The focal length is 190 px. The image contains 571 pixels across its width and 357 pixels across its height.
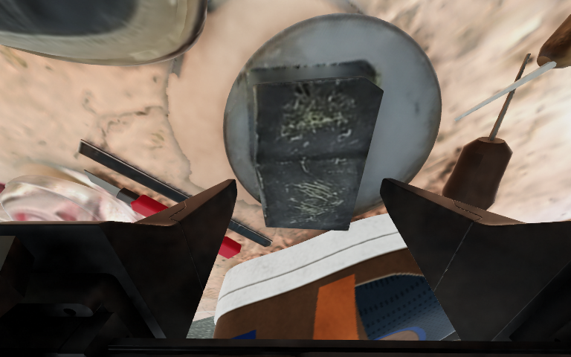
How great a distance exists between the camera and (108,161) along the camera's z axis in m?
0.143

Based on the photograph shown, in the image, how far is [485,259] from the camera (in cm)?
5.8

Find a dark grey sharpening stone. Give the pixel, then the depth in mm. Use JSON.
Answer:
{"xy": [296, 163], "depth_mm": 117}

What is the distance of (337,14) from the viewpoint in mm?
86

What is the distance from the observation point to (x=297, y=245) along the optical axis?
190 millimetres

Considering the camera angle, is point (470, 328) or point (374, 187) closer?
point (470, 328)

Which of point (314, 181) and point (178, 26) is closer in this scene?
point (178, 26)

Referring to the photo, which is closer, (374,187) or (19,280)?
(19,280)

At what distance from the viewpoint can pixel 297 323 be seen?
14.2 centimetres

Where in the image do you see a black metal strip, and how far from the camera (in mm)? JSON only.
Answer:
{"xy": [126, 172], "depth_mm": 148}

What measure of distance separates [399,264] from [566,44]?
13.5 centimetres

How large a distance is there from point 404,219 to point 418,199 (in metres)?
0.014

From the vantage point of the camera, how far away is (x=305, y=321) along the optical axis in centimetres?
14.0

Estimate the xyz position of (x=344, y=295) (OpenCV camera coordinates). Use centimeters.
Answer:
(4.3, 8.4, 13.6)

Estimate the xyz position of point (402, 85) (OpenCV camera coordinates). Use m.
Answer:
(0.062, -0.050, 0.100)

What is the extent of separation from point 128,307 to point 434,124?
0.518 ft

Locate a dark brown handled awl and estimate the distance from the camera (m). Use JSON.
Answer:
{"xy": [478, 163], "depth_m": 0.114}

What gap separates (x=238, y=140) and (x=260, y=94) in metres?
0.037

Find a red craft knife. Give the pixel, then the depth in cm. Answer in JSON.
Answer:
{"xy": [125, 195], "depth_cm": 15.4}

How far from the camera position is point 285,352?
0.134 feet

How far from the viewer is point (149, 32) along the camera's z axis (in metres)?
0.073
